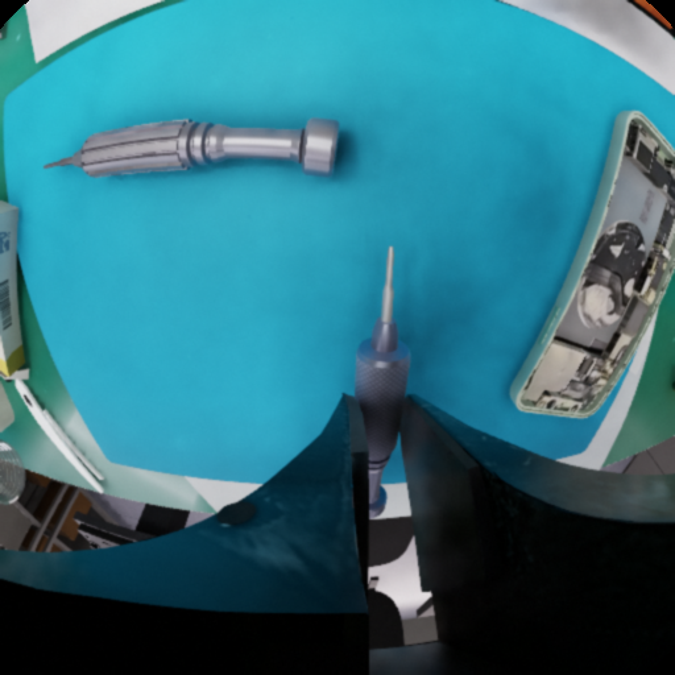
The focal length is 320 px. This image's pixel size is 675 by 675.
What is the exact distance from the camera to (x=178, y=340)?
11.7cm

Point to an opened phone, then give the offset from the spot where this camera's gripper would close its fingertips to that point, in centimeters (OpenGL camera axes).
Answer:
(575,364), offset (9.8, 0.5, -1.6)

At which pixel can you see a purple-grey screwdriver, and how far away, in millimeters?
(377,373), 85 millimeters

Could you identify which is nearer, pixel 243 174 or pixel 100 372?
pixel 243 174

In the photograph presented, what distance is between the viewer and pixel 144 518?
11.18 inches

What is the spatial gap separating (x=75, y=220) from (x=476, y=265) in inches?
6.16

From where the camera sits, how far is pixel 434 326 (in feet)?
0.376

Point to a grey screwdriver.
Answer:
(129, 145)

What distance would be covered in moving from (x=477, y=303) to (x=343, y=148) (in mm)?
73

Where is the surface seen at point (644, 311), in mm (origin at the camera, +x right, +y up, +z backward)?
(153, 13, -104)

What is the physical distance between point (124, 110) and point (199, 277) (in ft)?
0.232

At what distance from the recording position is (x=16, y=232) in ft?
0.283

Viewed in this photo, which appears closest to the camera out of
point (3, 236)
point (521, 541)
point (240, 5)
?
point (521, 541)

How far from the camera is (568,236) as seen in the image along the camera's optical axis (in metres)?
0.095

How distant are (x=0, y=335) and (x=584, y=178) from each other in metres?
0.277

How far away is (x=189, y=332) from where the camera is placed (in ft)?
0.378

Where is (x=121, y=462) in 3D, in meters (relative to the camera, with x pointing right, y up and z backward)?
(-0.142, -0.082, -0.162)

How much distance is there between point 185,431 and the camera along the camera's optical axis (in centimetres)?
14.3

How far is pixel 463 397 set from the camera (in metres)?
0.132

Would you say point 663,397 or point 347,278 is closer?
point 347,278
